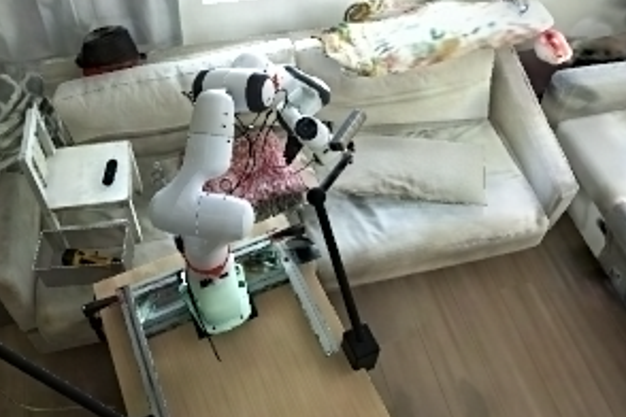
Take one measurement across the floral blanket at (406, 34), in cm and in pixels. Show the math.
Real span ≈ 95.3 cm
Edges: (321, 42), (553, 21)
Span in the image = √((553 − 321)² + (42 − 21)²) = 233 px
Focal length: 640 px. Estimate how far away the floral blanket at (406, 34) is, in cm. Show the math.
Distance = focal length × real span / span in the image = 640 × 95.3 / 233 = 261.8 cm
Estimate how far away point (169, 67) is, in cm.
242.9
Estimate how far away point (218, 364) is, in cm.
168.5
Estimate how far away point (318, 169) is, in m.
2.581
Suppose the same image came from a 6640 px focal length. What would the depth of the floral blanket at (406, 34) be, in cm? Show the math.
Distance = focal length × real span / span in the image = 6640 × 95.3 / 233 = 2715.8 cm
